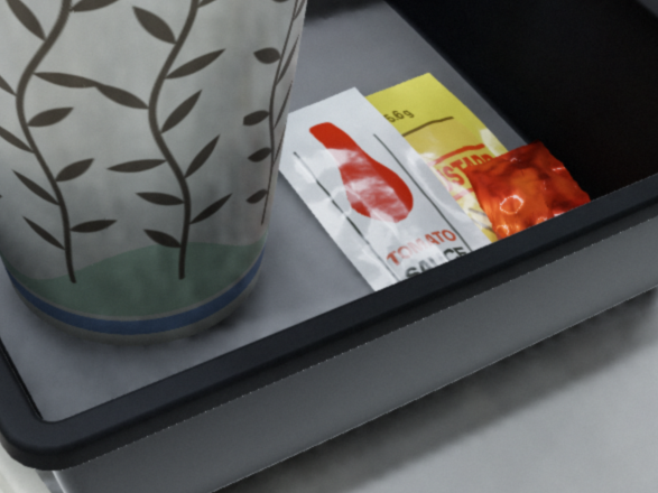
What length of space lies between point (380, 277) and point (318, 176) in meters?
0.035

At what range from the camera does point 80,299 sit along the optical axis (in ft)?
0.827

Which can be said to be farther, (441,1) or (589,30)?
(441,1)

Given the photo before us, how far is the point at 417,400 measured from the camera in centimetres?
26.3

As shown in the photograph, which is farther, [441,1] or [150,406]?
[441,1]

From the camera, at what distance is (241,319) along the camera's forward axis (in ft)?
0.892

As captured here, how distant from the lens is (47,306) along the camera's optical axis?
260 millimetres

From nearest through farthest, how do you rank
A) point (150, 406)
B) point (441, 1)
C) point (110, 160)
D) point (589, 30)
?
point (150, 406) < point (110, 160) < point (589, 30) < point (441, 1)

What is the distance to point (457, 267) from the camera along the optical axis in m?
0.217

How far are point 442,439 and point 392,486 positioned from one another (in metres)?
0.016

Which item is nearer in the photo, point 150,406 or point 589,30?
point 150,406

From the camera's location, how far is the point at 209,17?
0.199 meters

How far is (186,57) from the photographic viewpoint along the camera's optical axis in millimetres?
203

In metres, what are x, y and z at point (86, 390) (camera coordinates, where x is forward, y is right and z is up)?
(0.255, -0.051, -0.030)

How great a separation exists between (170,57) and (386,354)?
0.231 feet

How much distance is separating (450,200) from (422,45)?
67 millimetres

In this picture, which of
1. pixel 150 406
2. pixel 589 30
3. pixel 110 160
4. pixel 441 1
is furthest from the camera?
pixel 441 1

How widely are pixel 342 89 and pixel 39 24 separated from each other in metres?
0.147

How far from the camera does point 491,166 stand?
30.6cm

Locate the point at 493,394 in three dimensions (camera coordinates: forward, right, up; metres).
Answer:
(0.265, 0.036, -0.032)

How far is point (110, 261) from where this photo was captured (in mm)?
241

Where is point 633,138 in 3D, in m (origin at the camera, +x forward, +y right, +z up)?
(0.290, 0.072, 0.025)

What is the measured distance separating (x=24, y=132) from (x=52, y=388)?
0.064 metres
